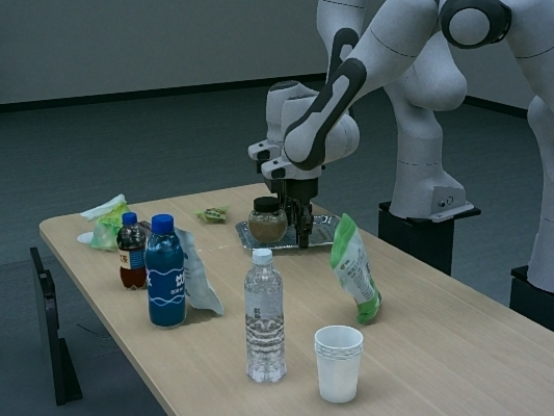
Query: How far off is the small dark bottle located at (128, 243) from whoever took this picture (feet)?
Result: 5.1
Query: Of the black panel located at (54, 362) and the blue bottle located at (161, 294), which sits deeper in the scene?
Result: black panel
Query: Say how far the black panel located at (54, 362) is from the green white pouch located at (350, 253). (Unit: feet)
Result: 4.6
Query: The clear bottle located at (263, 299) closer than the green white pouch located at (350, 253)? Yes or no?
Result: Yes
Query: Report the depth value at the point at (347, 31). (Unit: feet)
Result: 5.7
